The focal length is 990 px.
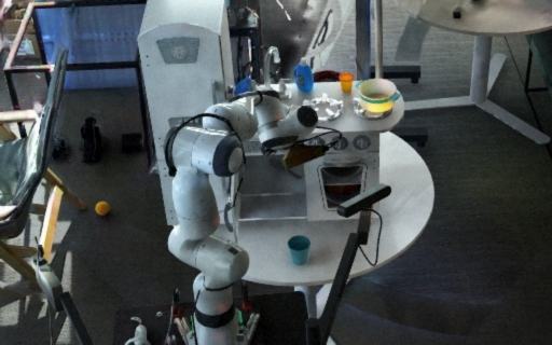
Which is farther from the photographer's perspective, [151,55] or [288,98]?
[288,98]

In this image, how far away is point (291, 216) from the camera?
350.3 cm

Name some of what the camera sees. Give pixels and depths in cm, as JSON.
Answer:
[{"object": "lounge chair", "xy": [23, 185], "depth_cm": 400.5}, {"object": "teal cup", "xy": [302, 247], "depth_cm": 343.1}]

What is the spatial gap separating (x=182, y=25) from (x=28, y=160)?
4.972 ft

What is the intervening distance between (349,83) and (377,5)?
0.985 feet

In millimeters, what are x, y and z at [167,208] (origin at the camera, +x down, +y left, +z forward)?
(127, 381, 3468)

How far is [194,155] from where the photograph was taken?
8.299 ft

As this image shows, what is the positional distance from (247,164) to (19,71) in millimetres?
1665

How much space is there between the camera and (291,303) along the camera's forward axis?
10.219 ft

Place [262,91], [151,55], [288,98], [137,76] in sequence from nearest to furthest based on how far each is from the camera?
[262,91]
[151,55]
[288,98]
[137,76]

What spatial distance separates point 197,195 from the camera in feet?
8.312

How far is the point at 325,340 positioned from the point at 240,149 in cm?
53.7

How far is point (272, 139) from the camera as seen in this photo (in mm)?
2872

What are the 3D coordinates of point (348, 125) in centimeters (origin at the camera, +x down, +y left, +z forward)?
(-15.6, -24.1, 327.3)

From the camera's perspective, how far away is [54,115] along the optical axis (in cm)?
385.9

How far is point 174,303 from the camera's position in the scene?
10.132ft

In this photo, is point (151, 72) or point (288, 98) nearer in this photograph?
point (151, 72)

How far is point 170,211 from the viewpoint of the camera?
136.81 inches
